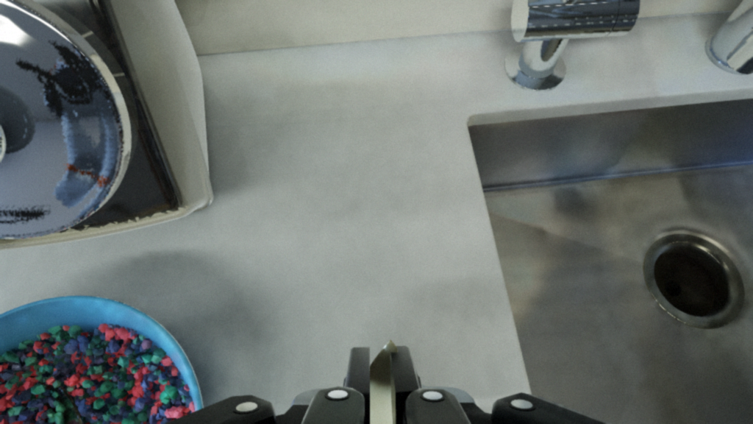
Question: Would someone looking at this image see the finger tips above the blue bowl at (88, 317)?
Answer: No.

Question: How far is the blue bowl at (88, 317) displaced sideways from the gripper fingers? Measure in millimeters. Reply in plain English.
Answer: Relative to the jaws, the side-to-side position of the blue bowl at (88, 317) is 185 mm to the left.

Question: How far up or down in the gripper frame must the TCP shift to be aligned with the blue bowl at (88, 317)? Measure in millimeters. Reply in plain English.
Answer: In gripper coordinates, the vertical correction needed to align with the blue bowl at (88, 317) is 17 mm down.

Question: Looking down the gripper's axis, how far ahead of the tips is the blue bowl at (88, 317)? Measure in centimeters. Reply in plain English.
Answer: Projected onto the approach axis, the distance from the fingertips to the blue bowl at (88, 317) comes to 14.6 cm.

